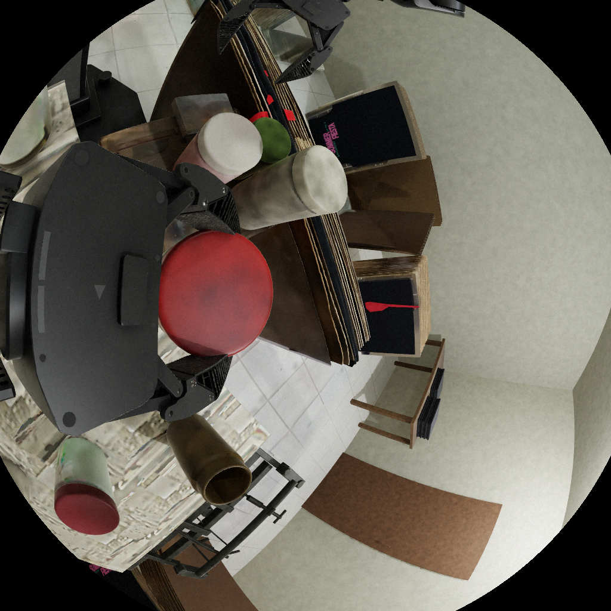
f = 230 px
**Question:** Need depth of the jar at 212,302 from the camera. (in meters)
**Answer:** roughly 0.154 metres

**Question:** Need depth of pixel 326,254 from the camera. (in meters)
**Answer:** roughly 0.540 metres

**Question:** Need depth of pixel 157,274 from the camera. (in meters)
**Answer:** roughly 0.071 metres

